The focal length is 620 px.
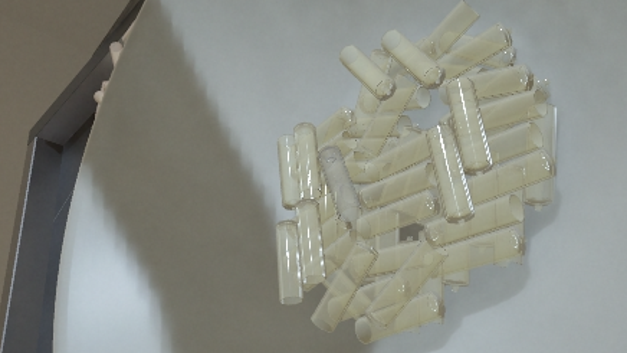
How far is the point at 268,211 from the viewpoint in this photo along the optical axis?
0.432 meters

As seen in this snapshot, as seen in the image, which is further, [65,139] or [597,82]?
[65,139]

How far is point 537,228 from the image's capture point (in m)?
0.296

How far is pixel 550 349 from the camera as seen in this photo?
0.223m

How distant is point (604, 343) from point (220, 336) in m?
0.245

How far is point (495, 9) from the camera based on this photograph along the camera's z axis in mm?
346

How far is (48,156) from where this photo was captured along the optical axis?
859mm

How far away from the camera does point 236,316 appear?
38.9 cm

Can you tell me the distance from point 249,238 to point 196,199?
0.048 m

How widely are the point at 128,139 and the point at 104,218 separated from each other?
2.35 inches

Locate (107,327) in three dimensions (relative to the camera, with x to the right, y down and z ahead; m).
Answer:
(-0.128, 0.094, 0.393)

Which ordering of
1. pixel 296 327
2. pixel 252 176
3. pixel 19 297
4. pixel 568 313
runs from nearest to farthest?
pixel 568 313, pixel 296 327, pixel 252 176, pixel 19 297

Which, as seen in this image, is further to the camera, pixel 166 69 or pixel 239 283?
pixel 166 69

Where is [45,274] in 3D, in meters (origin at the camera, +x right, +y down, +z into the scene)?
(-0.328, 0.120, 0.777)

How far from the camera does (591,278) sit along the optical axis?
224 mm

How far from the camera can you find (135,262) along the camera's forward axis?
42.0cm

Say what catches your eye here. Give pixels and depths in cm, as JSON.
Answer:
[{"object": "translucent vial", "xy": [332, 153], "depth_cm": 36.9}]

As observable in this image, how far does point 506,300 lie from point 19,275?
641 mm
